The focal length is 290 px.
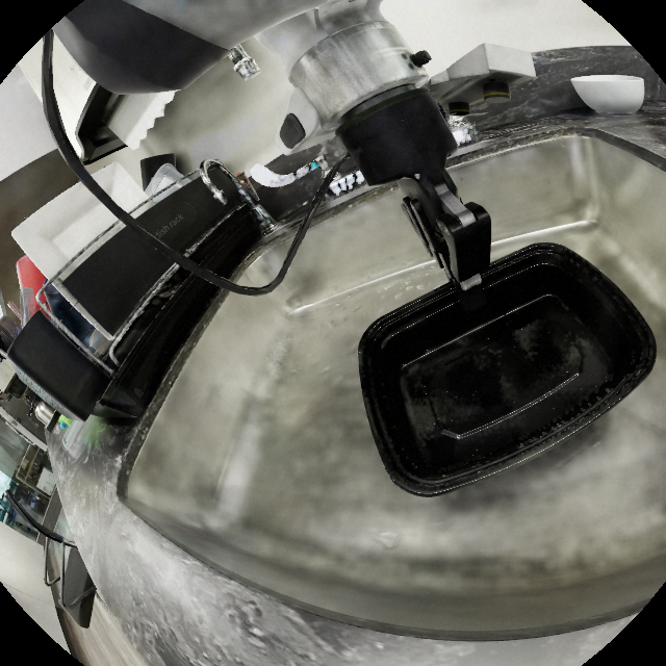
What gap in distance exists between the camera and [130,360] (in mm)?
241

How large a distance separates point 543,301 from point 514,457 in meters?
0.167

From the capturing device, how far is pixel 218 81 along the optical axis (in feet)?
1.097

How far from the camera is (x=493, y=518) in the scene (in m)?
0.153

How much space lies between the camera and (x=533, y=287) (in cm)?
22.0

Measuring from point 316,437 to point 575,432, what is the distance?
250mm

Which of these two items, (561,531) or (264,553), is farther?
(264,553)

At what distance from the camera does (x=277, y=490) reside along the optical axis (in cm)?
27.4

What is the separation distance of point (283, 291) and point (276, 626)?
453 millimetres

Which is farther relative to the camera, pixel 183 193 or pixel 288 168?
pixel 288 168

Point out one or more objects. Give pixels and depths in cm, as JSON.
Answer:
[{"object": "black dish rack", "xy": [110, 301], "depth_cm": 23.8}, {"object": "black plastic container", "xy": [537, 328], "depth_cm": 20.8}, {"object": "cutlery caddy", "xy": [69, 391], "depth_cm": 19.0}]

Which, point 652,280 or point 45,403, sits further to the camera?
point 45,403

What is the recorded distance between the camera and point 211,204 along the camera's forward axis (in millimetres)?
397

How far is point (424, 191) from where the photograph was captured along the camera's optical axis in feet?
0.519

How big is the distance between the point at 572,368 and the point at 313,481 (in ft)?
0.850

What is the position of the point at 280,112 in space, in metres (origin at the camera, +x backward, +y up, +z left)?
(-0.377, 0.370, 0.088)

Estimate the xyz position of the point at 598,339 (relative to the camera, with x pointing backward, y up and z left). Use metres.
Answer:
(-0.165, -0.006, -0.221)

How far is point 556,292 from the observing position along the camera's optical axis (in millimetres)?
211
